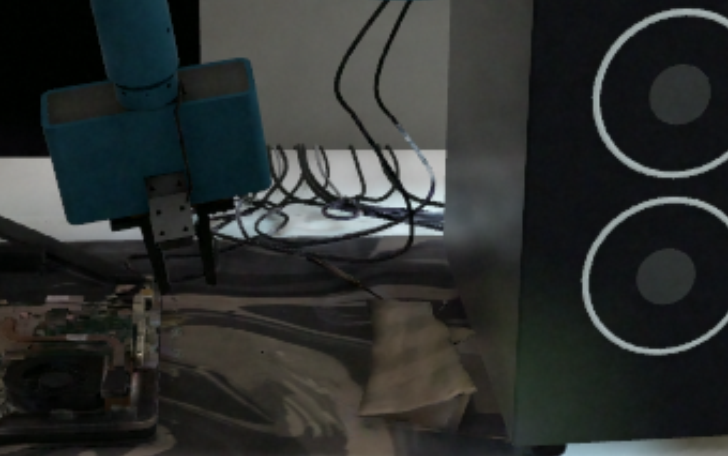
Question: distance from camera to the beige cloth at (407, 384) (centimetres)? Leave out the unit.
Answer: 131

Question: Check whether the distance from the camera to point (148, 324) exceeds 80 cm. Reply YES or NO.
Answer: YES.

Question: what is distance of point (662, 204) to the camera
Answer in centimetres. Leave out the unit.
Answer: 119

